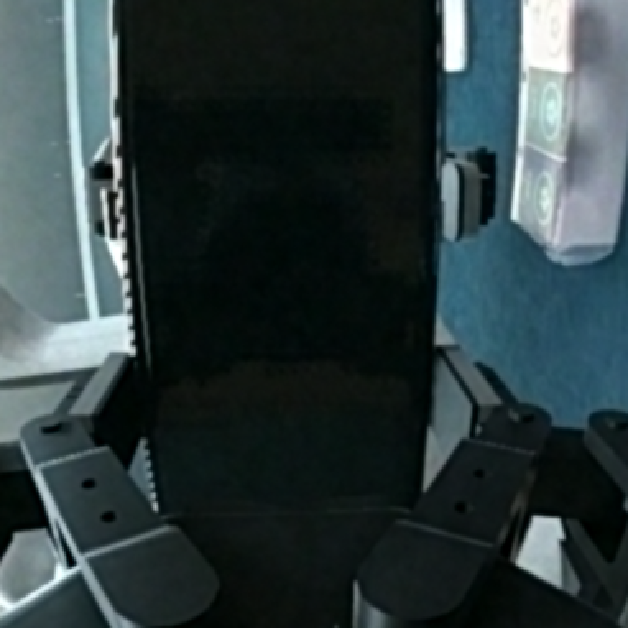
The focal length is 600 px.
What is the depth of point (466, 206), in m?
0.16
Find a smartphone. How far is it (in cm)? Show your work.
Pixel: (309, 350)
Endpoints: (118, 226), (443, 217)
Size in the image = √((443 - 118)² + (226 - 217)²) = 325 px
Actual size ≈ 7.3 cm
Depth = focal length · actual size / size in the image = 600 · 7.3 / 325 = 13.5 cm
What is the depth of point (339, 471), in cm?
14.8
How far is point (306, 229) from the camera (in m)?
0.13
